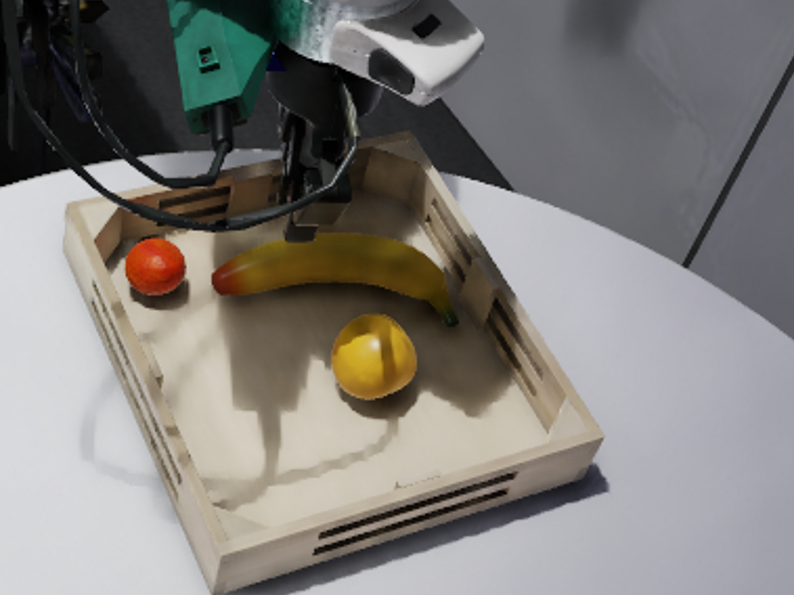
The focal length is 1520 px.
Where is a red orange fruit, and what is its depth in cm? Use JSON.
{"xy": [158, 267], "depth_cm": 106.9}
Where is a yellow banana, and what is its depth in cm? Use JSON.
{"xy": [260, 273], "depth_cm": 110.0}
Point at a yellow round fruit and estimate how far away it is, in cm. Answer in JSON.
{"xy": [373, 359], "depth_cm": 103.4}
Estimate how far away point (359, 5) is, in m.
0.866
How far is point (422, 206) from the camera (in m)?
1.179
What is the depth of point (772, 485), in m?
1.084
